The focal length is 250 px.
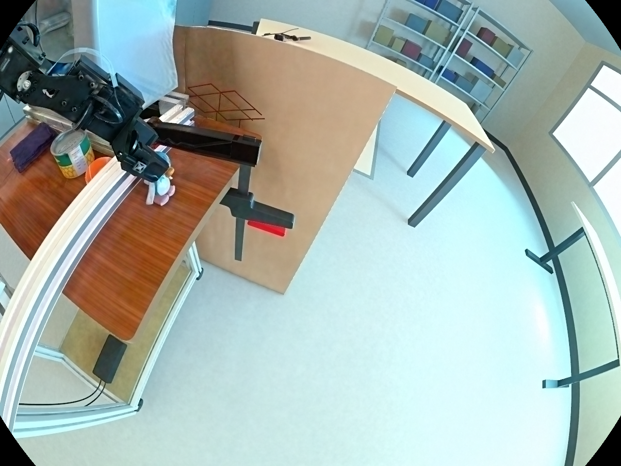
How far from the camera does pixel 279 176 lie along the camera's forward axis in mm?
518

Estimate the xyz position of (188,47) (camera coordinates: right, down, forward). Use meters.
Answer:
(-0.218, -0.332, 0.319)

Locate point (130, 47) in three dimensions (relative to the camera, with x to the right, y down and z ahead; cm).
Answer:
(-24.2, -24.9, 20.3)

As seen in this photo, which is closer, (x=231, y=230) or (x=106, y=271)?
(x=106, y=271)

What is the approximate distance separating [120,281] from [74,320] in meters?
0.79

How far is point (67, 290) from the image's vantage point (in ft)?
0.59

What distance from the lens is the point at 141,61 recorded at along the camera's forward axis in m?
0.24

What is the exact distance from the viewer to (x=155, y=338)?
2.172 feet

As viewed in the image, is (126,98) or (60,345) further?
(60,345)

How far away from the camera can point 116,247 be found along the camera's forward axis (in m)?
0.23

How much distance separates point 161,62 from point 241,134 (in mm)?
194

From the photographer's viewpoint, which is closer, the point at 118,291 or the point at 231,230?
the point at 118,291

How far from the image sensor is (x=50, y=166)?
0.24 meters

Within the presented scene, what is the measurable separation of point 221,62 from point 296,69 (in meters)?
0.14

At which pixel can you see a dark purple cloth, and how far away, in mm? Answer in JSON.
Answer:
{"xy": [46, 135], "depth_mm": 251}

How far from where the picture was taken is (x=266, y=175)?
1.726 feet

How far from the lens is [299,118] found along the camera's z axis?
0.40 metres

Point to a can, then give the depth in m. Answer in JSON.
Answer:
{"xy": [70, 160], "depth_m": 0.226}

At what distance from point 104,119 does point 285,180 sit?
40.1 centimetres
